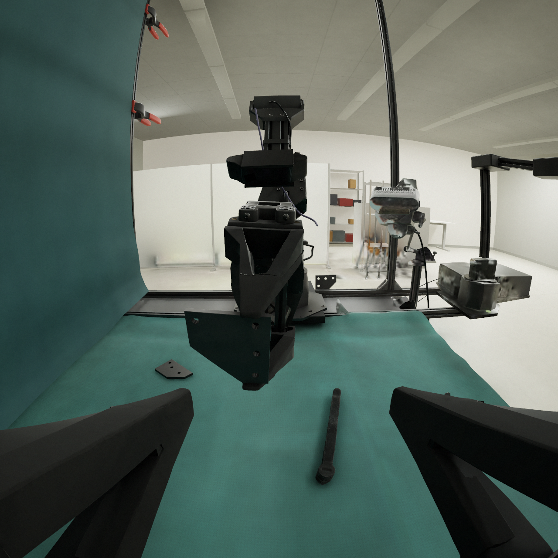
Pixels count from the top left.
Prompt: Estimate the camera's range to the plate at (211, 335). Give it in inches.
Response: About 6.8 in from the camera.

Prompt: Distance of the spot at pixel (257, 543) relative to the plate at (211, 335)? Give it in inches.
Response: ~7.3 in

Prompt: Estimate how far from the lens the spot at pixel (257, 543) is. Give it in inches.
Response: I'd estimate 6.4 in.

